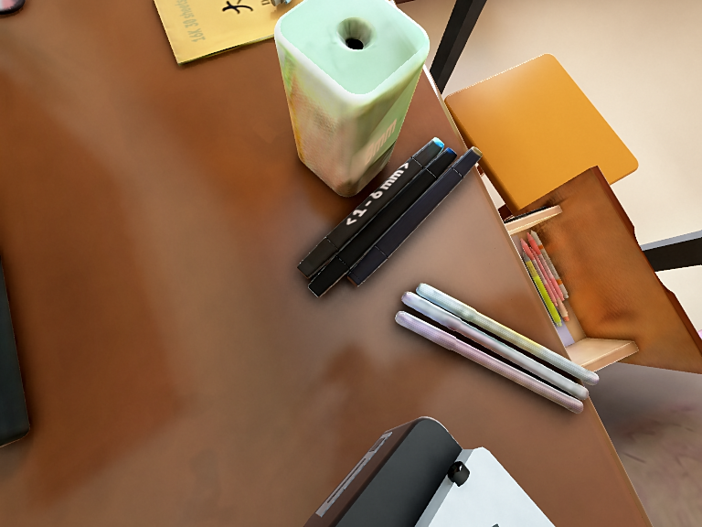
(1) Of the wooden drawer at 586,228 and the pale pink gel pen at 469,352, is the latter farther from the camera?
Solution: no
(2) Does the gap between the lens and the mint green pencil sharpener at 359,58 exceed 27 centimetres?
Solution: no
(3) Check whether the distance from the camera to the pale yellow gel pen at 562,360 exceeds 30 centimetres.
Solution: no
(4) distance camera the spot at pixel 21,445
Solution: 17.0 centimetres from the camera.
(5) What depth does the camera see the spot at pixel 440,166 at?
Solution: Close to 21.5 centimetres.
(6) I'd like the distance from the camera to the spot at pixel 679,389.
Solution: Looks like 57.7 centimetres.
